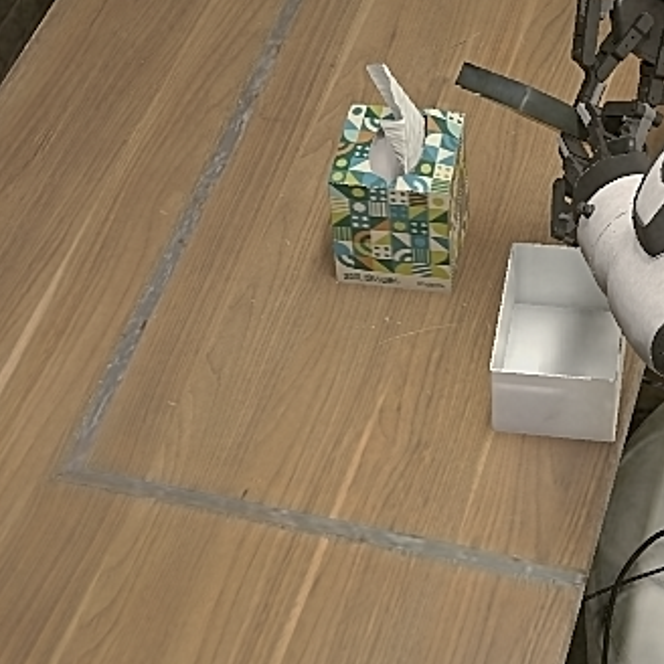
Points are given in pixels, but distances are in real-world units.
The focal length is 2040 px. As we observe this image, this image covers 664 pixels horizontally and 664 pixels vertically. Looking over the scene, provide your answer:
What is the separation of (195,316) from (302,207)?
17.4 cm

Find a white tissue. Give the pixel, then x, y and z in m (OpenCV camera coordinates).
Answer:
[399, 136], at (0.060, -0.174, 1.816)

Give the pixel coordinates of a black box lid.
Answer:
(488, 88)

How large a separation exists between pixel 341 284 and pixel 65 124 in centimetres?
38.1

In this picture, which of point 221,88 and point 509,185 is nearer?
point 509,185

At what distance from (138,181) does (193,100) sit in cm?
13.2

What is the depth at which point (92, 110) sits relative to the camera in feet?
7.017

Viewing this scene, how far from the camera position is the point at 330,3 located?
2.238m

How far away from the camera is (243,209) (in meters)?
2.018

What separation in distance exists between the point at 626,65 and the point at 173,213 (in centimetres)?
50.6

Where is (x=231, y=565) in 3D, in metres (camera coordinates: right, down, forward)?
(-0.083, 0.195, 1.718)

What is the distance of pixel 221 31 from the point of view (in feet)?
7.271

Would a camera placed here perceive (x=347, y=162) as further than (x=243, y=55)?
No

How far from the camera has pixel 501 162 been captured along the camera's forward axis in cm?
204.0

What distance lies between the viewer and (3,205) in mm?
2046

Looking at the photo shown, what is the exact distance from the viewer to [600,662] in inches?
91.43

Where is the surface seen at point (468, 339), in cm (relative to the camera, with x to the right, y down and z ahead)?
(12.6, 0.7, 187.7)

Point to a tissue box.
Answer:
[385, 233]

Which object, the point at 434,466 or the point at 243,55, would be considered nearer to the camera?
the point at 434,466

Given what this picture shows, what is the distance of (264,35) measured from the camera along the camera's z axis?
220.6 centimetres
